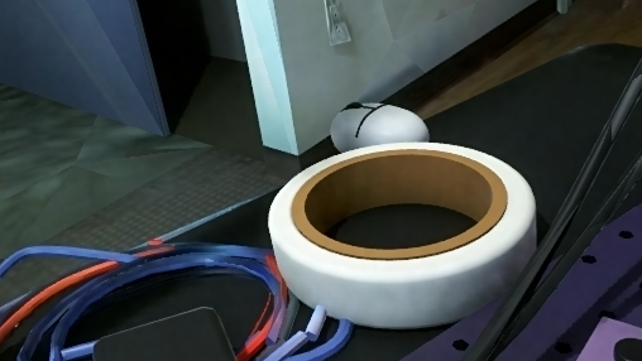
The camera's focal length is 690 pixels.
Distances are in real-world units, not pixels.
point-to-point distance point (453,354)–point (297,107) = 155.2 cm.
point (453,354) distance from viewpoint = 26.8 cm.
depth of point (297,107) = 179.6 cm.
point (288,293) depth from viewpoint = 32.5 cm.
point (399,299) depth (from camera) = 28.9 cm.
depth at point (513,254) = 29.9 cm.
